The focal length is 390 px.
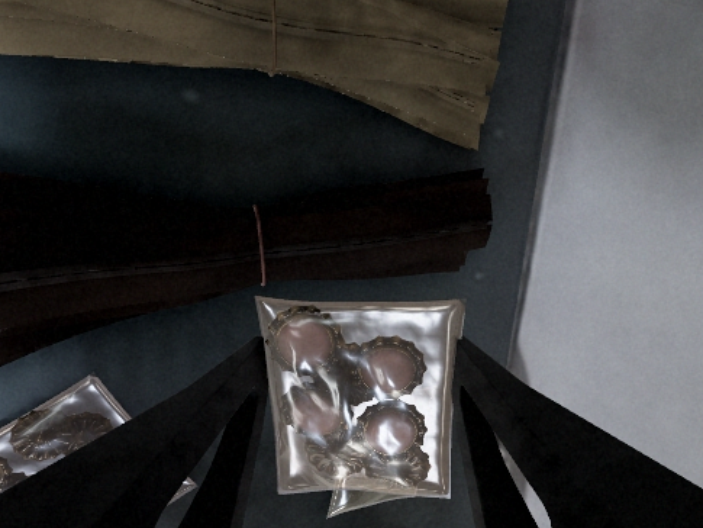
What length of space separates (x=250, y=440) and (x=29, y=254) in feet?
0.291

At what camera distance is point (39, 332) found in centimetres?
14.1

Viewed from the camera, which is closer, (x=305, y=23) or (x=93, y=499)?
(x=93, y=499)

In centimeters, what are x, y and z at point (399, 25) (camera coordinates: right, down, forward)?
(1.9, -9.1, 15.3)

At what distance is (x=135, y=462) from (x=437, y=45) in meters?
0.170

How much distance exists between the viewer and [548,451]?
57 millimetres

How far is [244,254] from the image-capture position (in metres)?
0.157

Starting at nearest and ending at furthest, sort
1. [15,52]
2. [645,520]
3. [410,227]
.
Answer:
1. [645,520]
2. [15,52]
3. [410,227]

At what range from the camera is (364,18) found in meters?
0.147

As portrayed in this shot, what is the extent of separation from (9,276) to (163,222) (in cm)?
4.5

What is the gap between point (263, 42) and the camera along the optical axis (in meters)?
0.144

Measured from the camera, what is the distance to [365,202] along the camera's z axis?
0.570 feet

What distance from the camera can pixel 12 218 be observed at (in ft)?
0.415

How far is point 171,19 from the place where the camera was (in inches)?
5.10

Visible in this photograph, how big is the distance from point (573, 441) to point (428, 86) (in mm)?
156

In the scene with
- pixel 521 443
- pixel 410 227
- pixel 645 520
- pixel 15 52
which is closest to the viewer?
pixel 645 520

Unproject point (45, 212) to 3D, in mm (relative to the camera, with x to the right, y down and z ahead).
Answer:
(-96, -16, 131)

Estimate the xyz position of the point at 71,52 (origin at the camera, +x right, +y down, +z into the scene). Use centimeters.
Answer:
(-8.7, -6.6, 13.1)

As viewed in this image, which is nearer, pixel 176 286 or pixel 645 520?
pixel 645 520

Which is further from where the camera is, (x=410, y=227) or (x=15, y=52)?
(x=410, y=227)

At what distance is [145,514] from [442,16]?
18.6cm

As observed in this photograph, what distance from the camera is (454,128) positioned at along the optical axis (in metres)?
0.188
